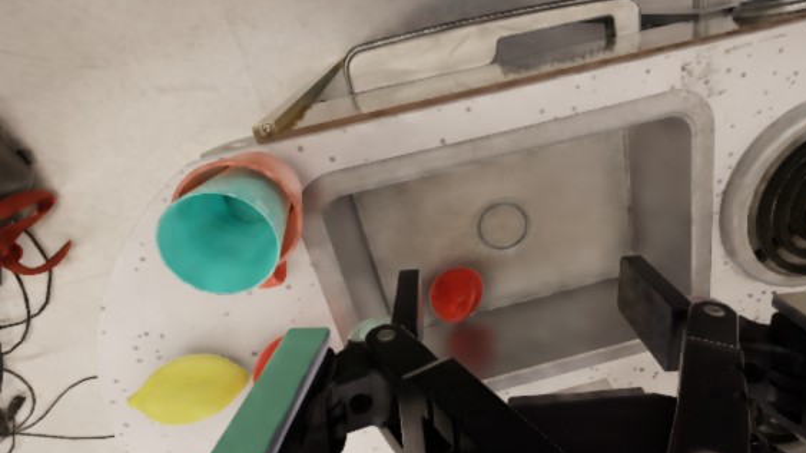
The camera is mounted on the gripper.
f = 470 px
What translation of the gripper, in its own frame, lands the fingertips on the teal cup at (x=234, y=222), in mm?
Left: 136mm / down: 11mm / forward: 89mm.

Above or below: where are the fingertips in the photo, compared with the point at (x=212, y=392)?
Above.

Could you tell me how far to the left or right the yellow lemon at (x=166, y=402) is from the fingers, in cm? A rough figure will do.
Left: 18cm.

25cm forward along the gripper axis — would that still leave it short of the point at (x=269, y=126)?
No.

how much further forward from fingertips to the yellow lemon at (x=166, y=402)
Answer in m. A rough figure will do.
About 0.07m.

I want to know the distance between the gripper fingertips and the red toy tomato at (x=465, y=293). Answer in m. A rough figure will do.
About 0.17m.

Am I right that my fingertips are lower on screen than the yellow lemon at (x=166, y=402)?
No.

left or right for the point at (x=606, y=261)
Right.

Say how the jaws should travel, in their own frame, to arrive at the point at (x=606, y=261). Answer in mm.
Right: 113mm / down: 91mm / forward: 195mm.

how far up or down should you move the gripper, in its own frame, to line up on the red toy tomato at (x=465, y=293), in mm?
Down: 90mm.

